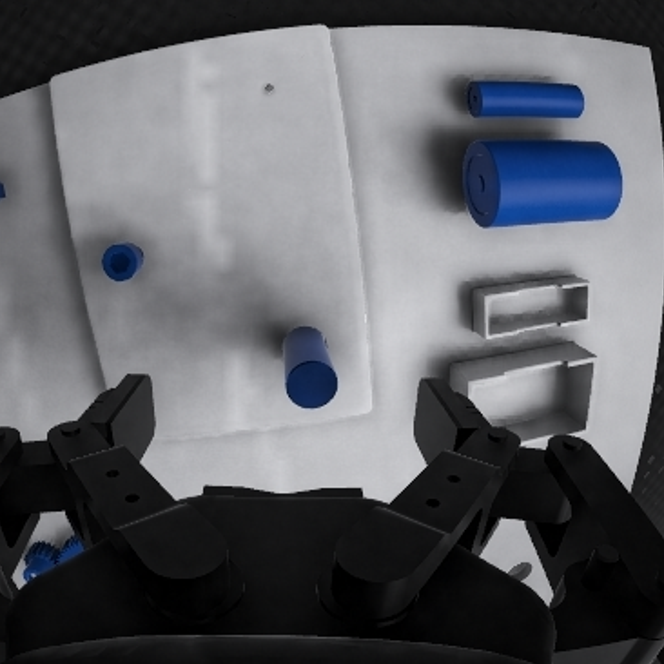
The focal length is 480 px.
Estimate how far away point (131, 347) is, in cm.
17.8
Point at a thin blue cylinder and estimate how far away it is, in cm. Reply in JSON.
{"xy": [525, 93], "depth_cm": 15.0}
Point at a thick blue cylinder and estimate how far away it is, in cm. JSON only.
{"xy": [566, 189], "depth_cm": 14.3}
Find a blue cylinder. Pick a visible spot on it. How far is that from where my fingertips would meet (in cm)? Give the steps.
Where the fingertips would meet: at (284, 397), depth ≈ 15.5 cm
Blue cylinder: at (314, 374), depth ≈ 14.3 cm
Forward = object depth - fingertip depth = 14.3 - 15.5 = -1.2 cm
Right of the fingertips ≈ 0.9 cm
Down from the fingertips ≈ -0.9 cm
Distance = √(forward² + right² + down²) = √((-1.2)² + 0.9² + (-0.9)²) = 1.7 cm
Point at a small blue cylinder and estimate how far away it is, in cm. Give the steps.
Pixel: (118, 258)
Edges: (105, 270), (141, 252)
Size in the image = √((141 - 105)² + (270 - 252)²) = 40 px
Actual size ≈ 1.4 cm
Distance = focal length × actual size / size in the image = 480 × 1.4 / 40 = 16.8 cm
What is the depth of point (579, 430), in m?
0.185
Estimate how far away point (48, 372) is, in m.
0.196
